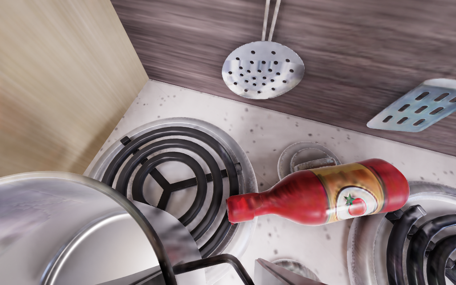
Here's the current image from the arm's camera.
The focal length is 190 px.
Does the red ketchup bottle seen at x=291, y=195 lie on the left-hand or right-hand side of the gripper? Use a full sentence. Relative to my fingers, the red ketchup bottle seen at x=291, y=195 is on my right.
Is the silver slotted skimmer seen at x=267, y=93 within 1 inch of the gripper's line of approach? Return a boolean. false
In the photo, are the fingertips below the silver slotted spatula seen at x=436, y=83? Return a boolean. True.
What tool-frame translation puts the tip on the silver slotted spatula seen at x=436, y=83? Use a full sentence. Reaching the silver slotted spatula seen at x=436, y=83 means the fingers travel 4.7 inches right, 2.8 inches up and 2.0 inches forward.
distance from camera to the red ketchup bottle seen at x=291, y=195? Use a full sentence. The distance between the lens and the red ketchup bottle seen at x=291, y=195 is 4.6 inches.
